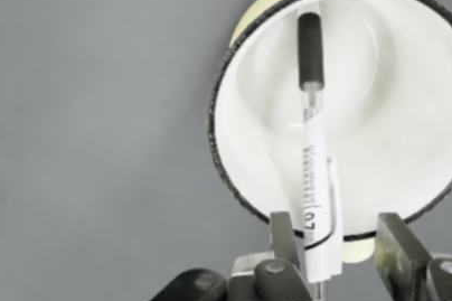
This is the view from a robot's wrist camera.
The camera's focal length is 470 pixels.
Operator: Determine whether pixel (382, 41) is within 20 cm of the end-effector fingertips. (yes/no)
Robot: Yes
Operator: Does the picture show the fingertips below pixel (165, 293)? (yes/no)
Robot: No.
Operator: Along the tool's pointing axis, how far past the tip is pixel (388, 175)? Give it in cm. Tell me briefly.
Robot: For the fingertips to be even with pixel (388, 175), the arm must advance 2.8 cm.
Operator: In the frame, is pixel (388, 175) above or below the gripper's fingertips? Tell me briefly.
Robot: In the frame, pixel (388, 175) is above the gripper's fingertips.
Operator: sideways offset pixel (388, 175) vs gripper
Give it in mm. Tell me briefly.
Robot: Centering the tool tip on pixel (388, 175) calls for a sideways translation of 28 mm right.
